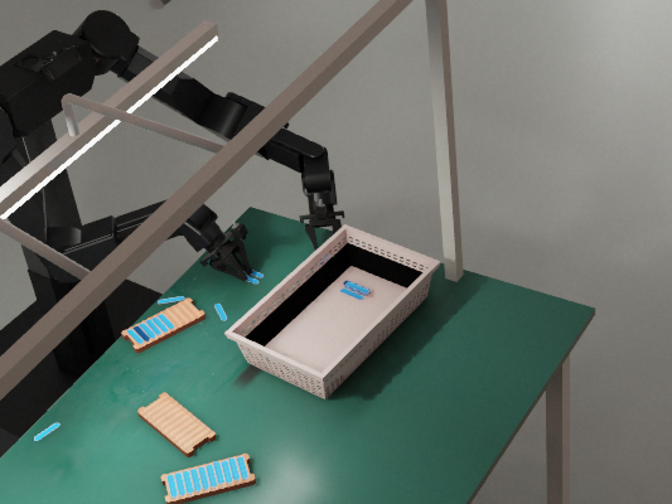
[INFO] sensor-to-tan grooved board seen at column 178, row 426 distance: 9.3 ft
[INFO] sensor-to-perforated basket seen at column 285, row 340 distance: 9.9 ft
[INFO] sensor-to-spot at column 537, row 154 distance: 15.3 ft
